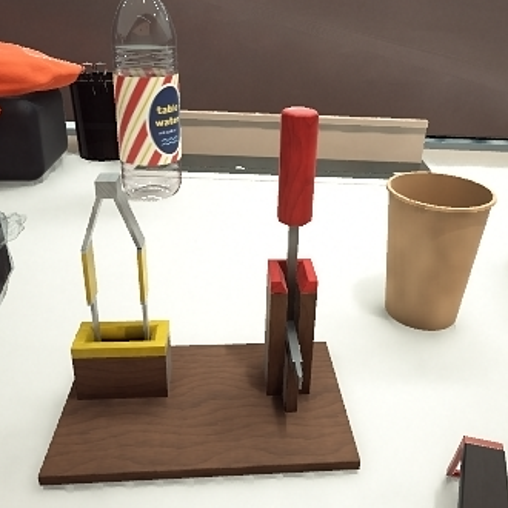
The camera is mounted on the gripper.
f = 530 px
| width of the brown paper cup at x=424, y=285 in scene | 58 millimetres. |
| the brown paper cup at x=424, y=285 longest dimension | 111 millimetres. |
| measured depth of the black flared handle at x=488, y=467 | 216 millimetres. |
| nearer the camera, the clear water bottle at x=143, y=113 or the brown paper cup at x=424, y=285 | The brown paper cup. |
